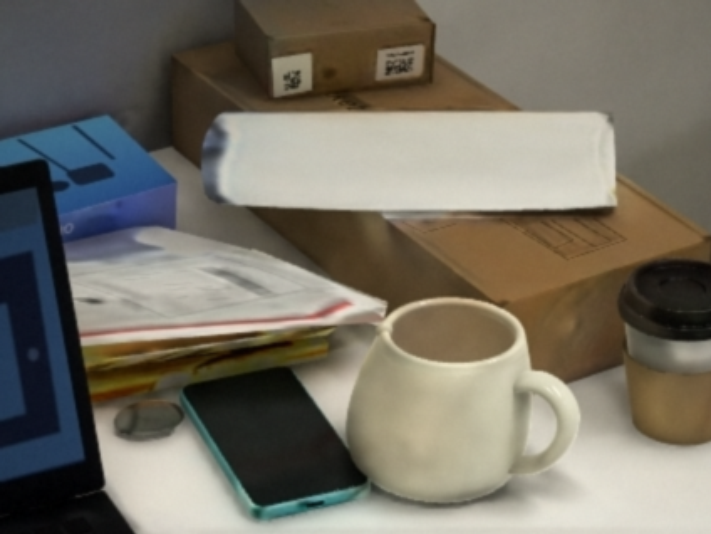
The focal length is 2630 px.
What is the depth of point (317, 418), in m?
1.73
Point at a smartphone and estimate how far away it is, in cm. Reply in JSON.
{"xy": [301, 452], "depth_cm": 169.1}
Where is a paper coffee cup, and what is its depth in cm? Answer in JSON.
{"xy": [681, 412], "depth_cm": 171.6}
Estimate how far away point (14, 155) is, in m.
1.95
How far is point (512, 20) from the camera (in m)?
2.28
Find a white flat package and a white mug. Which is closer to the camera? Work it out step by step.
White flat package: at (451, 175), depth ≈ 183.9 cm
White mug: at (450, 380), depth ≈ 161.1 cm
Compare the depths: 161.1 < 183.9
Closer: white mug
